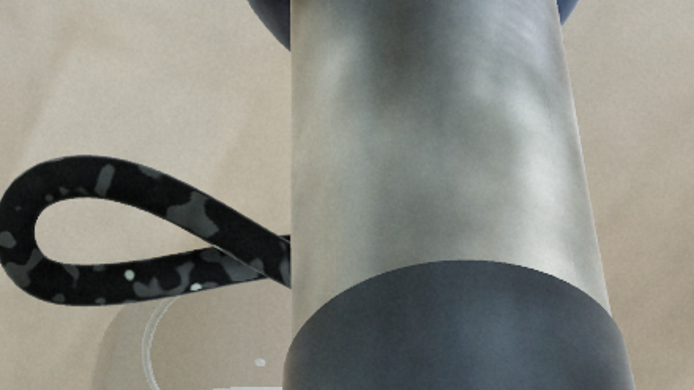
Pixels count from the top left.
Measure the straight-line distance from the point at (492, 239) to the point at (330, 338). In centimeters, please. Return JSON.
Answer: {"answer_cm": 1.4}
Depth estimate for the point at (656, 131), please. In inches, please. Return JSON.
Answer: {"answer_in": 12.2}
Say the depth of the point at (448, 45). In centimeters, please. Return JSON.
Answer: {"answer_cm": 14.5}
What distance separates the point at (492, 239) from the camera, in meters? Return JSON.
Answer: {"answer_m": 0.130}
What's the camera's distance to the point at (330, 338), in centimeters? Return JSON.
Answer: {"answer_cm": 12.7}
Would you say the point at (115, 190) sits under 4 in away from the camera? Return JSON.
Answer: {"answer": false}
